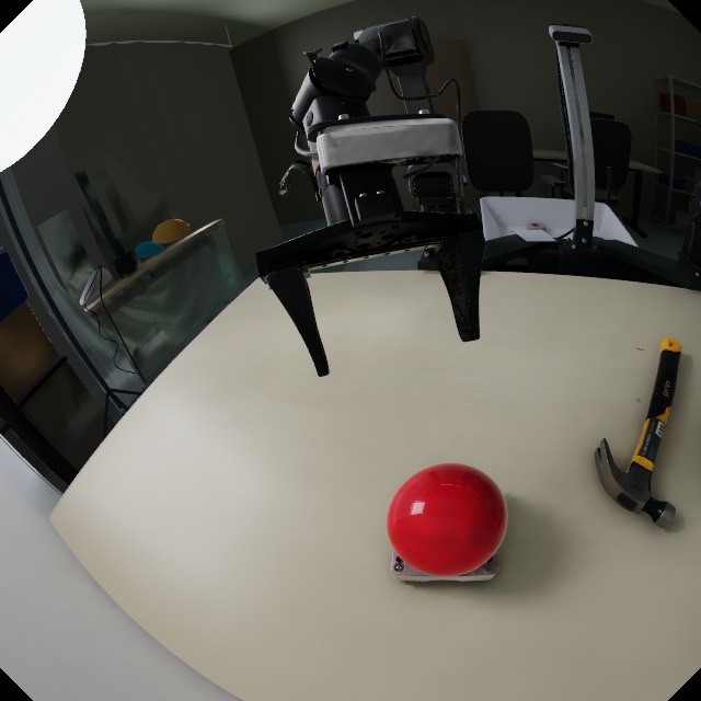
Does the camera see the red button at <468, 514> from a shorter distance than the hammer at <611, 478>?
yes

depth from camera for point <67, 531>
0.276 m

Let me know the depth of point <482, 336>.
0.431 m

